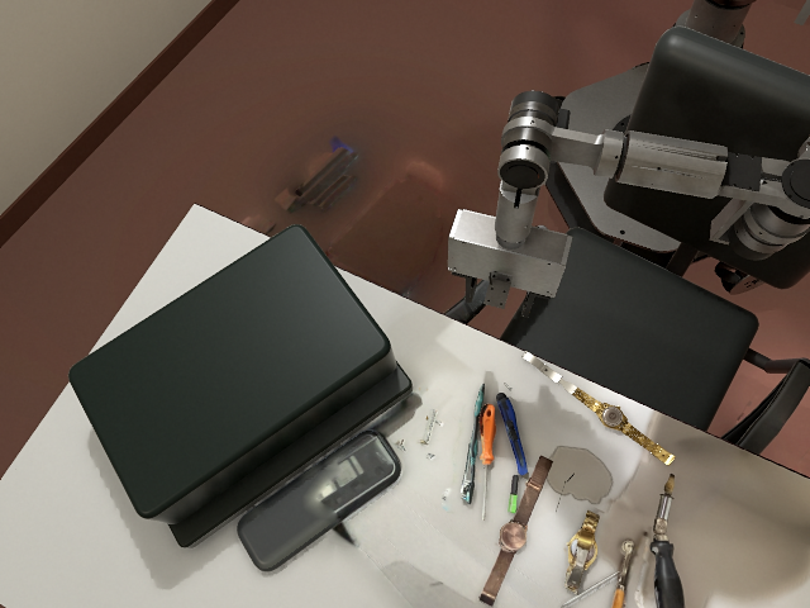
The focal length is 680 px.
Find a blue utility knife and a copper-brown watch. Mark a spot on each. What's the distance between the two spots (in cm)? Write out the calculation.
Blue utility knife: at (522, 462), depth ≈ 102.3 cm
Copper-brown watch: at (509, 535), depth ≈ 98.7 cm
Offset across the image ≈ 9.9 cm
Depth offset = 102.3 − 98.7 = 3.6 cm
Total distance = √(offset across the image² + depth offset²) = √(9.9² + 3.6²) = 10.5 cm
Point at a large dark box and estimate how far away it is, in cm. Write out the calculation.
Location: (246, 336)
Edges: (113, 469), (361, 304)
Apparent size = √((361 − 113)² + (469 − 304)²) = 298 px
Real size ≈ 41.5 cm
Depth = focal length × real size / apparent size = 680 × 41.5 / 298 = 94.7 cm
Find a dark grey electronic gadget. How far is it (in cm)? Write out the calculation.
Location: (318, 509)
Edges: (246, 551), (390, 448)
Apparent size = √((390 − 246)² + (551 − 448)²) = 177 px
Real size ≈ 25.7 cm
Depth = focal length × real size / apparent size = 680 × 25.7 / 177 = 98.7 cm
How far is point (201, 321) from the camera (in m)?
1.02
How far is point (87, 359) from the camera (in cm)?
101.4
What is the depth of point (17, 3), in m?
1.82
